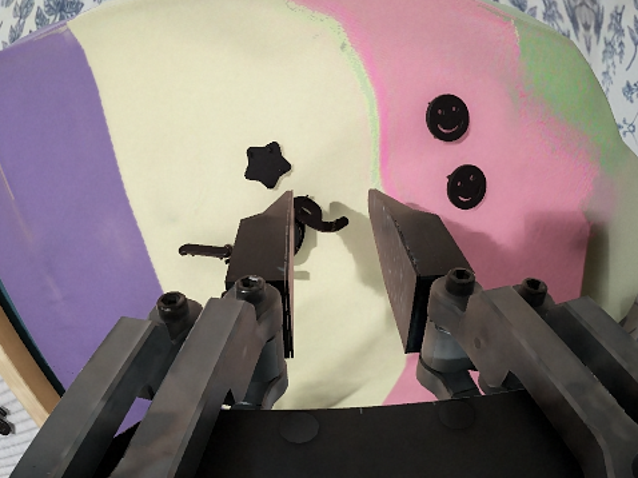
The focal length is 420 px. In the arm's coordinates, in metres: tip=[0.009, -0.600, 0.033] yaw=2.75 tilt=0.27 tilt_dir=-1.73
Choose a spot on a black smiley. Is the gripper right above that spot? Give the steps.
Black smiley: pixel (474, 188)
Going straight down, the gripper lands at: (330, 188)
Gap right in the picture ~ 0.059 m
Gap up in the picture ~ -0.002 m
Picture right, in the arm's axes = (cos(yaw), sin(yaw)) = (cos(2.75), sin(2.75)) = (-0.924, 0.382)
Picture up, in the arm's axes = (-sin(yaw), cos(yaw)) = (-0.382, -0.924)
Move = gap right * picture right + gap up * picture up = 0.059 * (-0.924, 0.382) + (-0.002) * (-0.382, -0.924) = (-0.054, 0.024) m
New position = tip + move = (0.009, -0.600) + (-0.054, 0.024) = (-0.045, -0.576) m
Distance to move = sqrt((-0.054)**2 + 0.024**2) = 0.059 m
Lined up (within 0.02 m)? 0.059 >= 0.02, so no
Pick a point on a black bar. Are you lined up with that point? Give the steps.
Black bar: pixel (211, 250)
Going straight down, the gripper lands at: (330, 188)
Gap right in the picture ~ -0.044 m
Gap up in the picture ~ -0.020 m
Picture right, in the arm's axes = (cos(yaw), sin(yaw)) = (cos(2.75), sin(2.75)) = (-0.924, 0.382)
Picture up, in the arm's axes = (-sin(yaw), cos(yaw)) = (-0.382, -0.924)
Move = gap right * picture right + gap up * picture up = -0.044 * (-0.924, 0.382) + (-0.020) * (-0.382, -0.924) = (0.048, 0.002) m
New position = tip + move = (0.009, -0.600) + (0.048, 0.002) = (0.057, -0.598) m
Distance to move = sqrt(0.048**2 + 0.002**2) = 0.048 m
Lined up (within 0.02 m)? 0.048 >= 0.02, so no
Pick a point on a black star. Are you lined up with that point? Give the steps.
Black star: pixel (270, 172)
Going straight down, the gripper lands at: (330, 188)
Gap right in the picture ~ -0.022 m
Gap up in the picture ~ 0.007 m
Picture right, in the arm's axes = (cos(yaw), sin(yaw)) = (cos(2.75), sin(2.75)) = (-0.924, 0.382)
Picture up, in the arm's axes = (-sin(yaw), cos(yaw)) = (-0.382, -0.924)
Move = gap right * picture right + gap up * picture up = -0.022 * (-0.924, 0.382) + 0.007 * (-0.382, -0.924) = (0.018, -0.015) m
New position = tip + move = (0.009, -0.600) + (0.018, -0.015) = (0.027, -0.615) m
Distance to move = sqrt(0.018**2 + (-0.015)**2) = 0.023 m
Lined up (within 0.02 m)? 0.023 >= 0.02, so no
